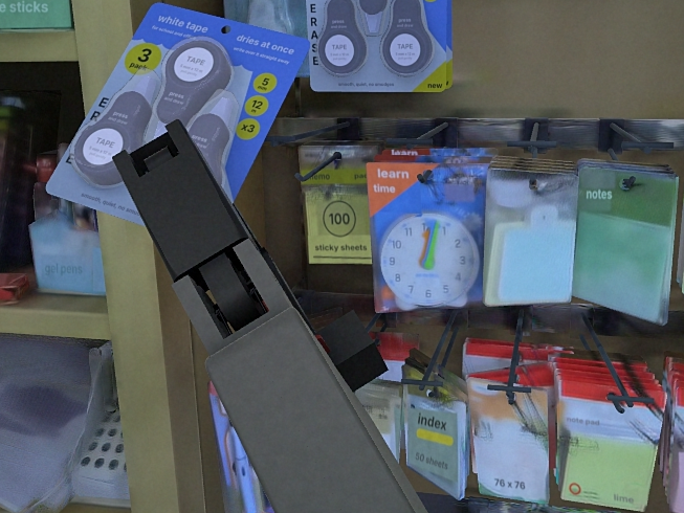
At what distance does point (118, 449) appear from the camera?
79.3cm

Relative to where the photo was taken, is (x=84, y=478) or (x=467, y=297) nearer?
(x=467, y=297)

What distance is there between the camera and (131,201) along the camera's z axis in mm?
489

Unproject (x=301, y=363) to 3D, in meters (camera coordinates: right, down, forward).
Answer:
(-0.016, 0.043, 0.305)

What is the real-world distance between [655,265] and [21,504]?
2.004 feet

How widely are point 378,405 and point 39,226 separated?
1.217 feet

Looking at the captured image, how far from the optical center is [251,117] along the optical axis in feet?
1.636

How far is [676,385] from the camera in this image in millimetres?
673

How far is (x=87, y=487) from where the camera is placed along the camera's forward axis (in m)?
0.806

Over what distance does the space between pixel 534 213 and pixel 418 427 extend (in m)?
0.241

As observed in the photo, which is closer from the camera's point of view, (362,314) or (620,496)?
(620,496)

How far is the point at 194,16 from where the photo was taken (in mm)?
540

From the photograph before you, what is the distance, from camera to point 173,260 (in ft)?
1.166

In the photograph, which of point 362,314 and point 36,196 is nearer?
point 36,196

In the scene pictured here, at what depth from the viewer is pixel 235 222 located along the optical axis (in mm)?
358

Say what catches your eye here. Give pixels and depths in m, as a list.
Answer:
- pale blue notepad [532,263]: 0.639 m

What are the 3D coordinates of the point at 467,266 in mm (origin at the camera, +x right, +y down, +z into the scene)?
(115, 9, 684)

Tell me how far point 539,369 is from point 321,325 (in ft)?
0.795
